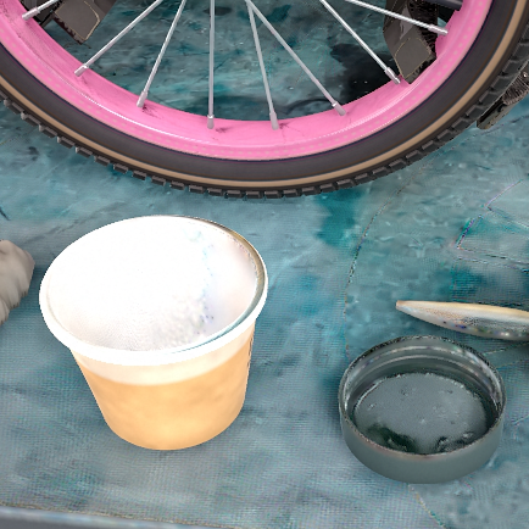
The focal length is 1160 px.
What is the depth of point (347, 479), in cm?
61.3
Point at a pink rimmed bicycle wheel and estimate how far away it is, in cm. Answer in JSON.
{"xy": [4, 28], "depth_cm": 70.8}
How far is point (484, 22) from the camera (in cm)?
67.8
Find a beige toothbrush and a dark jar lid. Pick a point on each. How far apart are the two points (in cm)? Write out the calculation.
Beige toothbrush: pixel (472, 317), depth ~ 68.3 cm
Dark jar lid: pixel (441, 399), depth ~ 65.0 cm
Difference in the image plane ~ 5.0 cm
Depth difference = 68.3 - 65.0 = 3.3 cm
Straight-line distance = sqrt(difference in the image plane**2 + depth difference**2) = sqrt(5.0**2 + 3.3**2) = 6.0 cm
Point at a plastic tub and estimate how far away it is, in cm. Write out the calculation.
Pixel: (124, 289)
Edges: (112, 223), (233, 420)
Size in the image = sqrt((233 - 112)**2 + (420 - 223)**2) = 231 px
Physical size ~ 12.7 cm
Depth = focal length * physical size / size in the image = 1160 * 12.7 / 231 = 63.8 cm
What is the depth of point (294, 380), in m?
0.669
